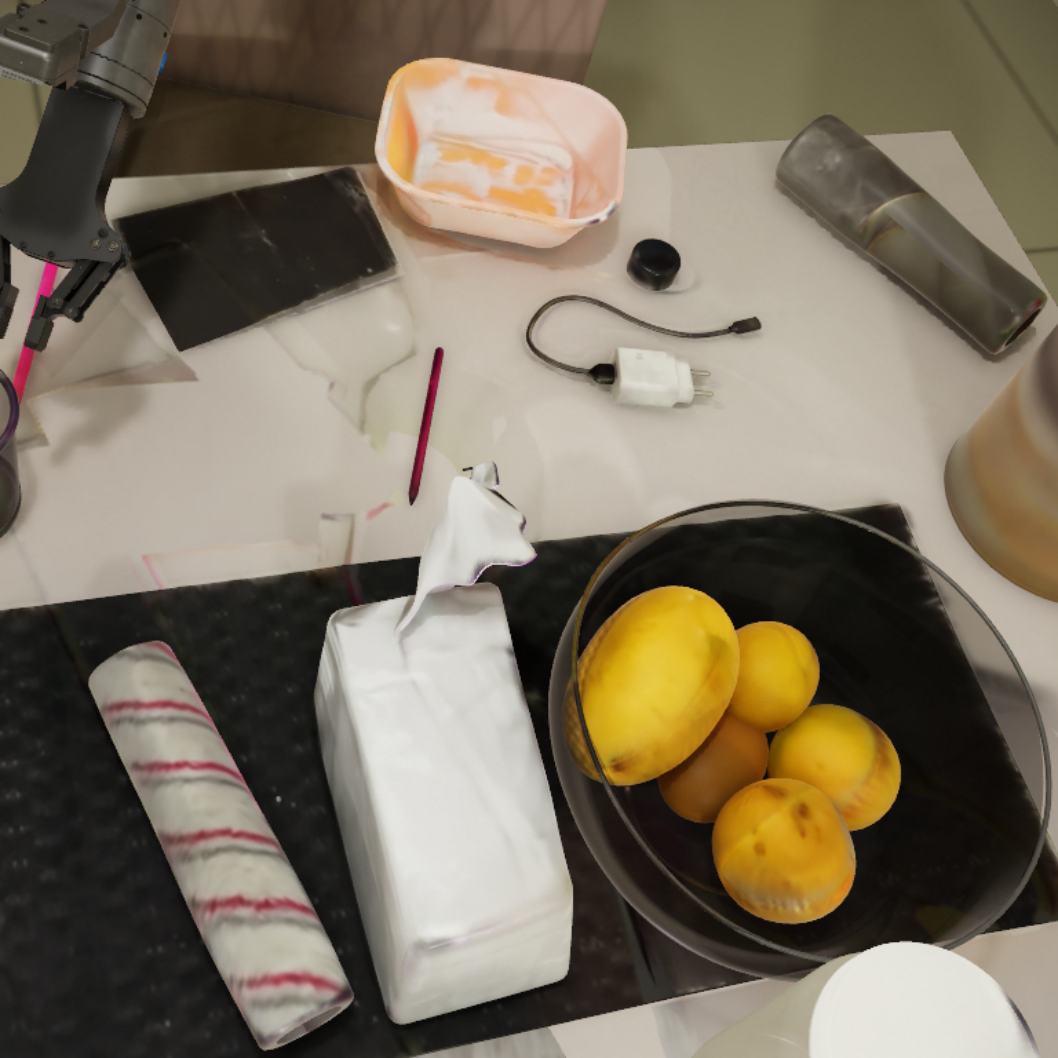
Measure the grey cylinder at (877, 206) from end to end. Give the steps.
Physical span ≈ 23.8 cm
Edge pixels: (795, 136), (1023, 332)
Apparent span = √((1023 − 795)² + (332 − 136)²) = 301 px
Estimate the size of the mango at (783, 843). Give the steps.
Physical span ≈ 8.0 cm
Edge pixels: (783, 778), (783, 922)
Apparent span = 922 − 778 = 144 px
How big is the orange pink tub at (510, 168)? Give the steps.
Physical span ≈ 19.2 cm
Edge pixels: (377, 130), (625, 178)
Apparent span = √((625 − 377)² + (178 − 130)²) = 253 px
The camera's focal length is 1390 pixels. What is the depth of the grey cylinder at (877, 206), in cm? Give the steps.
Depth = focal length × physical span / apparent span = 1390 × 23.8 / 301 = 109.9 cm
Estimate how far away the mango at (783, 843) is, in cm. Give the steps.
Depth = focal length × physical span / apparent span = 1390 × 8.0 / 144 = 77.2 cm
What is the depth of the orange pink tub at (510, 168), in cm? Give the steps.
Depth = focal length × physical span / apparent span = 1390 × 19.2 / 253 = 105.5 cm
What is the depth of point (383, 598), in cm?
89.9
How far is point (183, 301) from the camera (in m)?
1.002
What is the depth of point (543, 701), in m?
0.877
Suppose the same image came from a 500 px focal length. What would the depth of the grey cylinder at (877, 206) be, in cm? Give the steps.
Depth = focal length × physical span / apparent span = 500 × 23.8 / 301 = 39.5 cm
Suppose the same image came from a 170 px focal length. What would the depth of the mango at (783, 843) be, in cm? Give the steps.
Depth = focal length × physical span / apparent span = 170 × 8.0 / 144 = 9.4 cm
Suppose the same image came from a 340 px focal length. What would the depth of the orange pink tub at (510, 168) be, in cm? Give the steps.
Depth = focal length × physical span / apparent span = 340 × 19.2 / 253 = 25.8 cm
